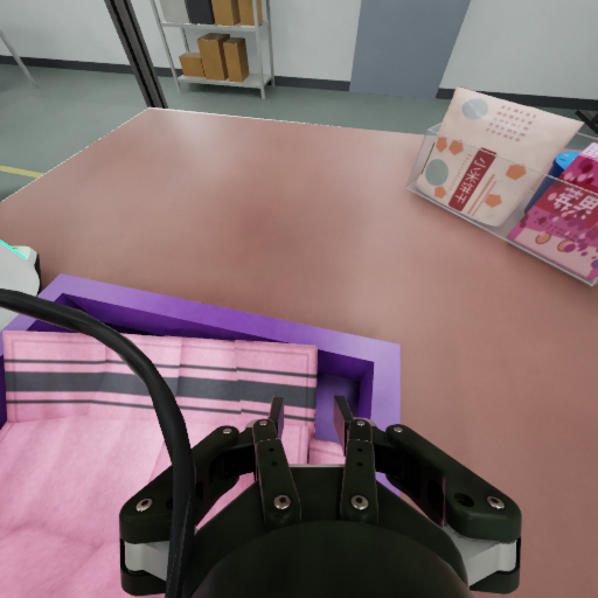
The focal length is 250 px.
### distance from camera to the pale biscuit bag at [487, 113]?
0.342 m

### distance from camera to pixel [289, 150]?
0.561 m

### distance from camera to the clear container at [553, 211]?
0.330 m

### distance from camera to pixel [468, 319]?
0.311 m

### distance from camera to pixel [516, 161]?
0.339 m

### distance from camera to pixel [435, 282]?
0.345 m

